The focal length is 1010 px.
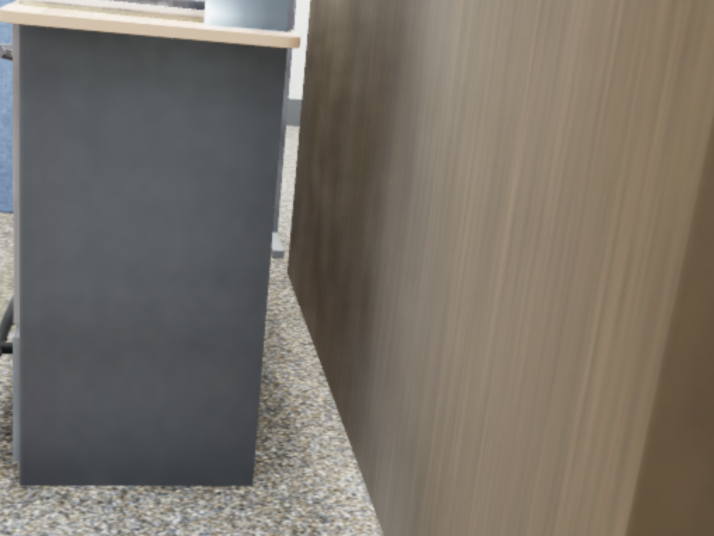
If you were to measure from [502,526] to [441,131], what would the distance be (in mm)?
390

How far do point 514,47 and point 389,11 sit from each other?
0.461 metres

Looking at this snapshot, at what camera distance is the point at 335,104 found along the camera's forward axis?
1.547m

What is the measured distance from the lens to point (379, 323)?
1.190m

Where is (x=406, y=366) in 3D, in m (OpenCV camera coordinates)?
(0.052, 0.104, 1.058)

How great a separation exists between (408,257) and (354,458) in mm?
348

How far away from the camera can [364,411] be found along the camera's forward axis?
125.2cm

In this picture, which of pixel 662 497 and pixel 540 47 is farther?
pixel 540 47

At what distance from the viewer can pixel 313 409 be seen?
1425mm

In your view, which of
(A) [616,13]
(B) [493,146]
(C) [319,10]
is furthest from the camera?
(C) [319,10]

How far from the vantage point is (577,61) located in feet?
2.169

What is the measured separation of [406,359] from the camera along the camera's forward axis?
106.0cm

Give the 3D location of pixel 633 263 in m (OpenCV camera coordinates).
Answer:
(0.156, -0.003, 0.571)

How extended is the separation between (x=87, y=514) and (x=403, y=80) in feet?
1.947

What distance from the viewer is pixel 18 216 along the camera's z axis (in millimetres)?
1069

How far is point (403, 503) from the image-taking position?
1.044m

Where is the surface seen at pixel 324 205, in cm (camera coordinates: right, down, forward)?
(-5.1, -9.9, 160.8)

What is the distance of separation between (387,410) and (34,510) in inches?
15.93

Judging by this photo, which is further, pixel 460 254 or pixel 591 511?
pixel 460 254

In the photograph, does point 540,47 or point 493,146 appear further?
point 493,146

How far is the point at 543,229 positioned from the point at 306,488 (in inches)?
24.11

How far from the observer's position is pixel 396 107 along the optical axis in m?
1.155

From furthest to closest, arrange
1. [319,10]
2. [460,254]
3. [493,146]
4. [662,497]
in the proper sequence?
[319,10] > [460,254] > [493,146] > [662,497]
